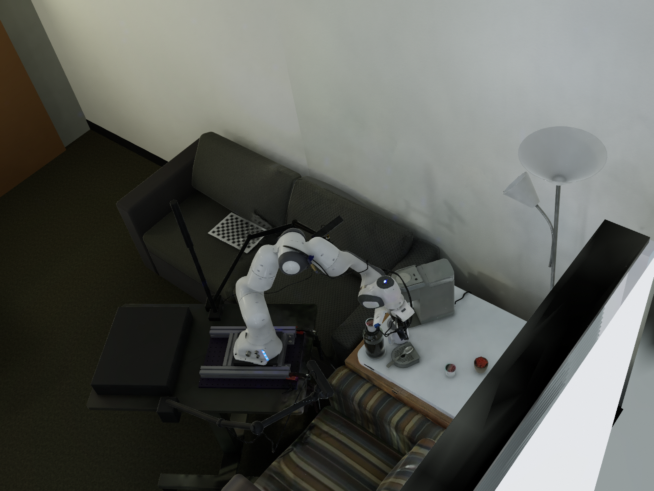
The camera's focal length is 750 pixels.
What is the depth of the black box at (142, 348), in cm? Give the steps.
True span ~ 44.7 cm
Edges: (130, 395), (154, 306)
Apparent span = sqrt((154 - 130)**2 + (395 - 306)**2) = 92 px
Depth = focal length * true span / apparent span = 750 * 44.7 / 92 = 364.4 cm
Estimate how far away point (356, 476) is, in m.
3.296
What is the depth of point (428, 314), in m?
3.462
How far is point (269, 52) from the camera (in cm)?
382.4
